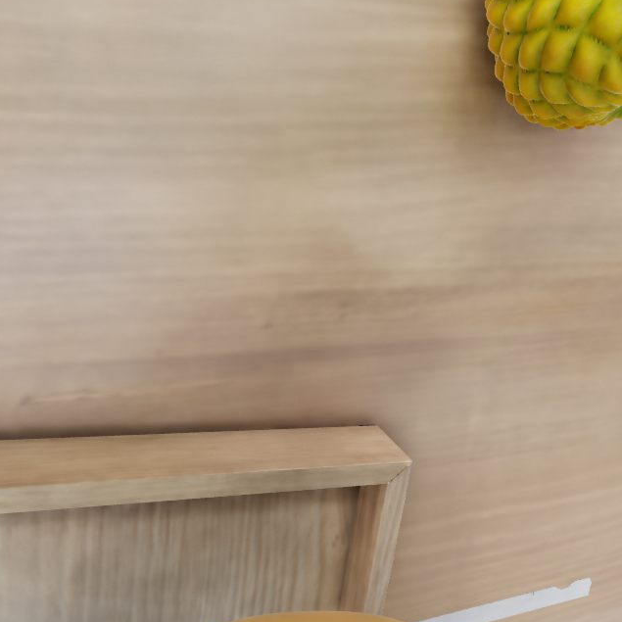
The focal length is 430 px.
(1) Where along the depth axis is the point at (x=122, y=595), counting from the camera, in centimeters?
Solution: Along the camera's viewing axis, the point at (x=122, y=595) is 13.9 cm out.
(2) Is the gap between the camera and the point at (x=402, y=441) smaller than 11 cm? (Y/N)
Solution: N
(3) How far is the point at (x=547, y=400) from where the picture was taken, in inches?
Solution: The point at (x=547, y=400) lies at roughly 7.8 in from the camera.
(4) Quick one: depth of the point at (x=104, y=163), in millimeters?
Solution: The point at (x=104, y=163) has a depth from the camera of 114 mm.
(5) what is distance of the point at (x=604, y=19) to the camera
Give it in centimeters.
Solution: The point at (x=604, y=19) sits 10.3 cm from the camera.
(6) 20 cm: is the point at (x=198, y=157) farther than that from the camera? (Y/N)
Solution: N
